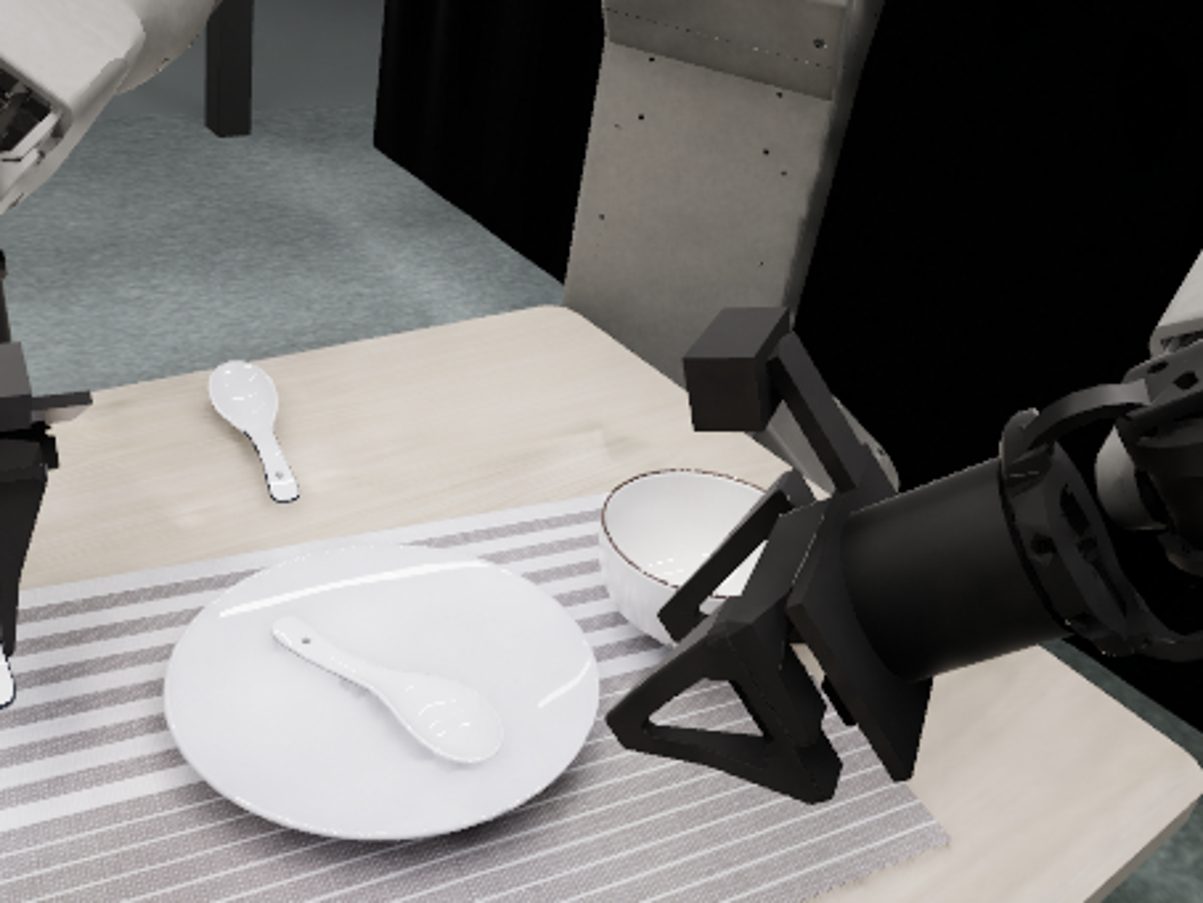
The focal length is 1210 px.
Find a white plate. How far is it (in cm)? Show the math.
Pixel: (229, 700)
Edges: (164, 692), (598, 692)
Apparent size = 598 - 164 = 434 px
Real size ≈ 20.0 cm
Distance = focal length × real size / apparent size = 1210 × 20.0 / 434 = 55.8 cm
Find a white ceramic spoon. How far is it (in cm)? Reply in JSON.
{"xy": [258, 403], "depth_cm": 78.3}
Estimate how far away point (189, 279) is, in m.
2.24
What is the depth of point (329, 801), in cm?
51.6
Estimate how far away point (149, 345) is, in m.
2.01
